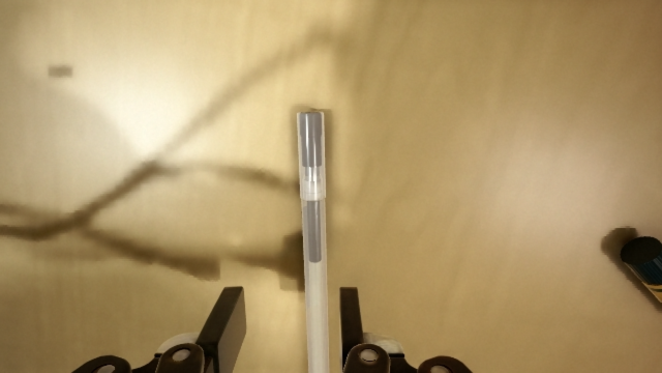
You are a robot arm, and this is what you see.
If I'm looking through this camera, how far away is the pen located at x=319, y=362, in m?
The depth is 0.177 m.
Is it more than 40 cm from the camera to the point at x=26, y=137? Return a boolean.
false
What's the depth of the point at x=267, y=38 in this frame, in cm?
Estimated at 15.0 cm.
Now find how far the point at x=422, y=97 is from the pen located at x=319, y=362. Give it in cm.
Close to 12.9 cm.
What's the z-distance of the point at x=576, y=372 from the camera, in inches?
I'd estimate 7.4 in.
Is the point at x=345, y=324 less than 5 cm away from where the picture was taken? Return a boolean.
false
